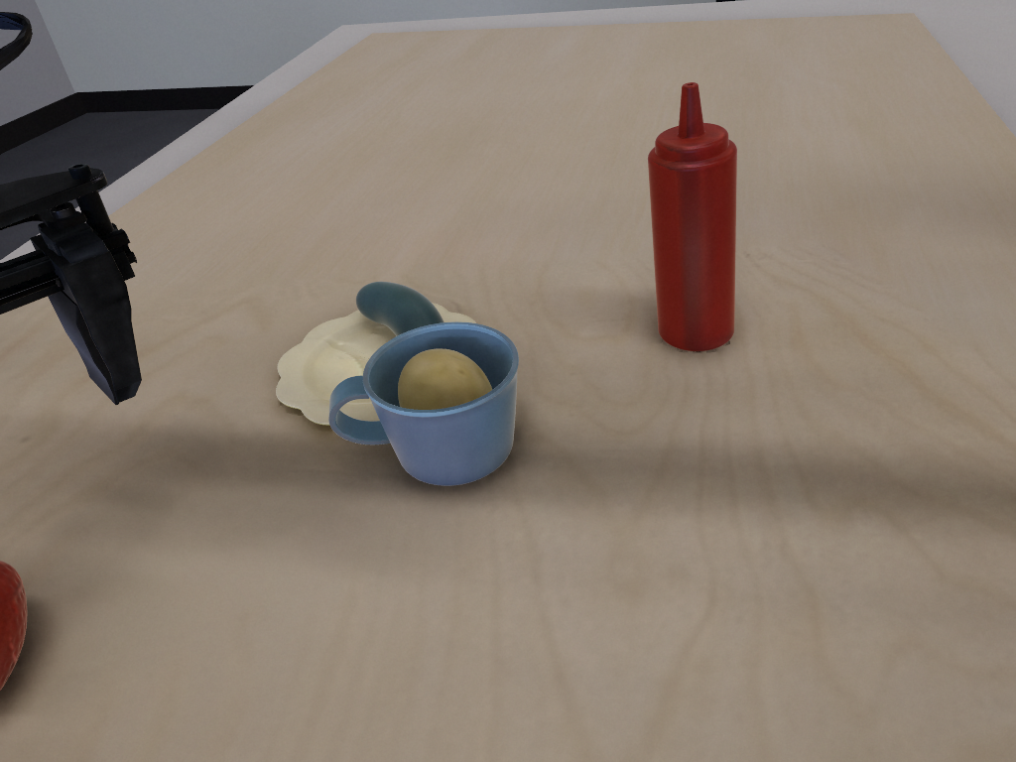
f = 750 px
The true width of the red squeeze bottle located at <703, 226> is 3 cm.
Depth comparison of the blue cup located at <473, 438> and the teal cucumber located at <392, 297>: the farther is the teal cucumber.
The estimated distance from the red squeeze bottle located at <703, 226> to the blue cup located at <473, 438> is 13 cm.
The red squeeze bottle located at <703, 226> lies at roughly 30 cm from the camera.
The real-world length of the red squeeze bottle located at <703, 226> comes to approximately 11 cm.
